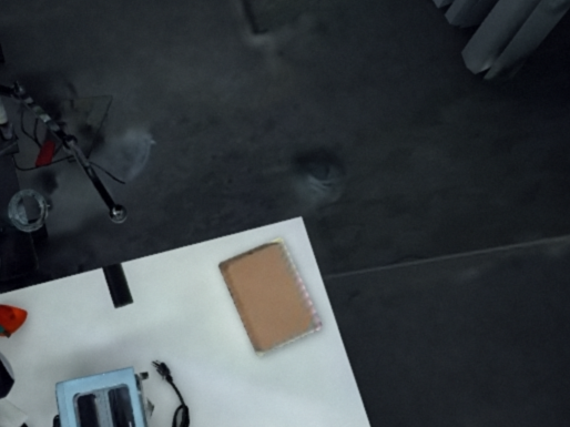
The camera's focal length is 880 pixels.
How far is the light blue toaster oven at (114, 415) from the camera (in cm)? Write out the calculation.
Real size ≈ 20.7 cm
Opposite edges: (56, 415), (147, 415)
Size in the image = 147 - 56 = 91 px
Distance = focal length · real size / size in the image = 880 · 20.7 / 91 = 200.2 cm
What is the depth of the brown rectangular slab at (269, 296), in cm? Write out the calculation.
Real size ≈ 26.7 cm
Opposite edges: (249, 250), (290, 342)
Size in the image = √((290 - 249)² + (342 - 250)²) = 101 px
Distance = focal length · real size / size in the image = 880 · 26.7 / 101 = 232.6 cm
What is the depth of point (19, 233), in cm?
238.0
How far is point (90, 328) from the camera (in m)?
2.271
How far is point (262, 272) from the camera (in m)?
2.371
